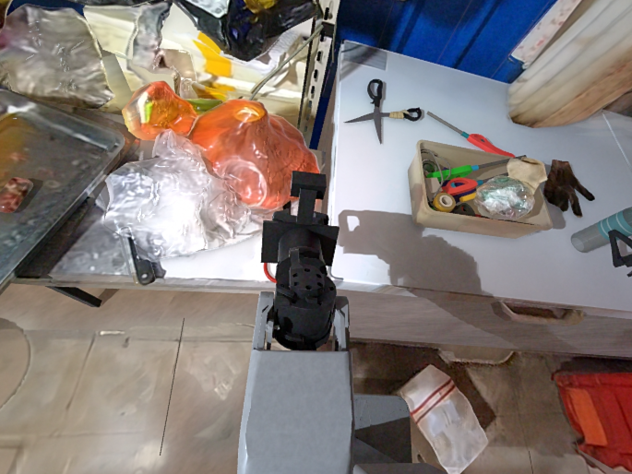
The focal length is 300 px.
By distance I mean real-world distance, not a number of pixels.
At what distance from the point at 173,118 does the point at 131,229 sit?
0.232 metres

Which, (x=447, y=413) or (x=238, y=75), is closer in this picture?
(x=238, y=75)

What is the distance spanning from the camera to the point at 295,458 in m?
0.238

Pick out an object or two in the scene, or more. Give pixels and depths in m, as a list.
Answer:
- white towel [453, 420]: 1.118 m
- orange bag [234, 151]: 0.605 m
- black plastic bag [213, 5]: 0.582 m
- long cream panel [629, 5]: 0.576 m

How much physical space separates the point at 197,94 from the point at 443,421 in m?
1.336

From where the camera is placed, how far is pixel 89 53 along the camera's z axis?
70.9cm

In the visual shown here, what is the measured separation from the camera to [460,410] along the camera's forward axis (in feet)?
3.676

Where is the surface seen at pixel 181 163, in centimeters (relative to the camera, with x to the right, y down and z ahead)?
(-24.5, -13.8, 58.6)

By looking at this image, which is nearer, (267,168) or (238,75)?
(267,168)

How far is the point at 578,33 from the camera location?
703mm

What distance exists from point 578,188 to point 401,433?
0.962m

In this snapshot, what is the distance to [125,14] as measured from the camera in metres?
0.640

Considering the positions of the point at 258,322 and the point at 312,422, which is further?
the point at 258,322

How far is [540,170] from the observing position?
0.603m

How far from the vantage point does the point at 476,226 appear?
2.059 ft

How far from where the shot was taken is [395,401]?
1.076 metres

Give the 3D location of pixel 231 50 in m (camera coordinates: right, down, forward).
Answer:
(-0.162, -0.369, 0.604)

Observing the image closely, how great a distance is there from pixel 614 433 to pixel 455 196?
4.541 ft
